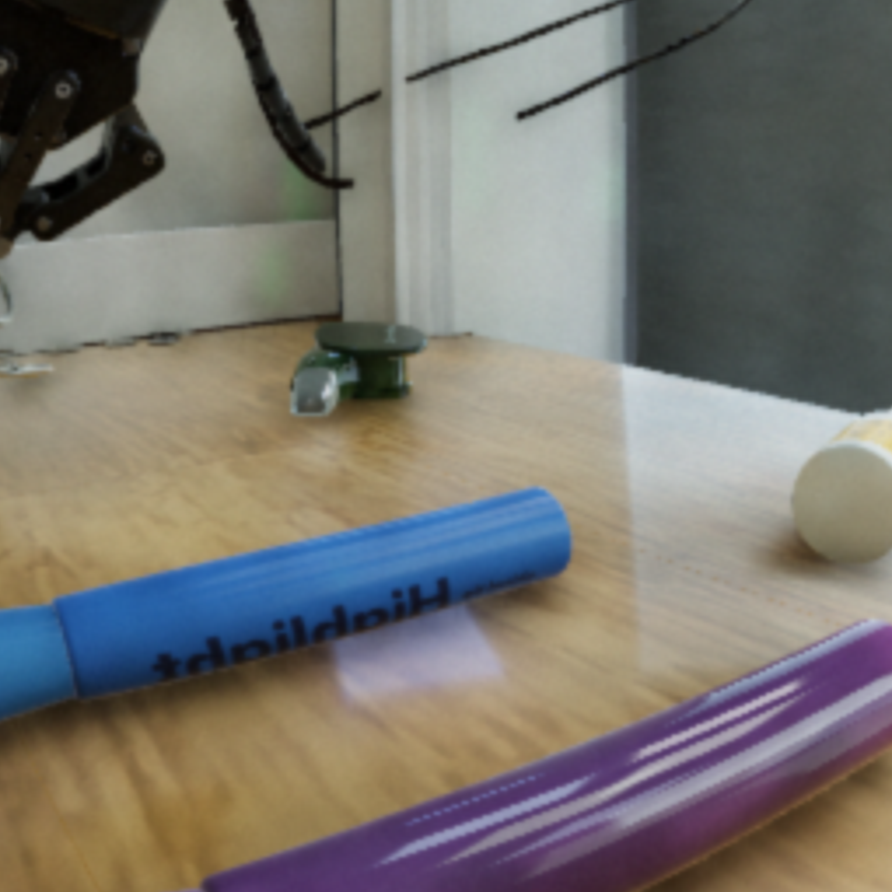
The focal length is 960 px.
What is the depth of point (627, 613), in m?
0.168
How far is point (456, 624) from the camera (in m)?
0.166
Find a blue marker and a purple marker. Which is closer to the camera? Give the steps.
Blue marker: at (407, 564), depth ~ 15.7 cm
Purple marker: at (750, 753), depth ~ 9.7 cm
Comparison: 9.7 < 15.7
Answer: purple marker
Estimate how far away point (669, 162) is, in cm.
58.2
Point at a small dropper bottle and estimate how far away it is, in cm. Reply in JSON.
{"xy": [841, 505], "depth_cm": 18.4}
